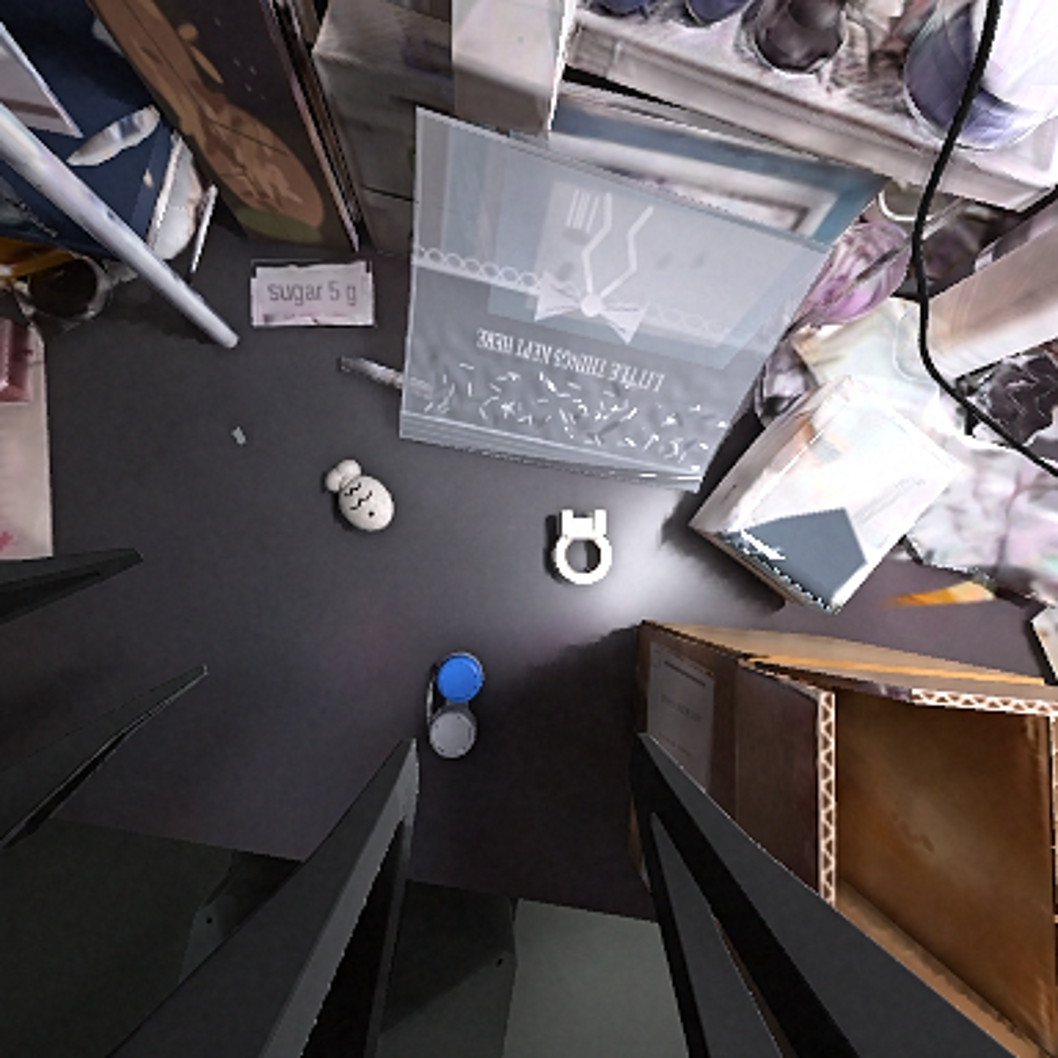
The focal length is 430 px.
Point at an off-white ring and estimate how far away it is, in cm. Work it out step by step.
Position in the image: (585, 530)
Endpoints: (581, 517), (581, 583)
Apparent span = 583 - 517 = 66 px
Physical span ~ 4.4 cm
Distance = focal length * physical span / apparent span = 430 * 4.4 / 66 = 28.7 cm
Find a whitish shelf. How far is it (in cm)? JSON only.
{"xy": [624, 45], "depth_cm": 16.5}
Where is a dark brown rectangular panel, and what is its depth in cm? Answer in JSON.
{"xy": [216, 59], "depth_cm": 19.6}
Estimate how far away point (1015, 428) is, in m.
0.29
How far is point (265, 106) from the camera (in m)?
0.21
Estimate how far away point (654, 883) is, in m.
0.09
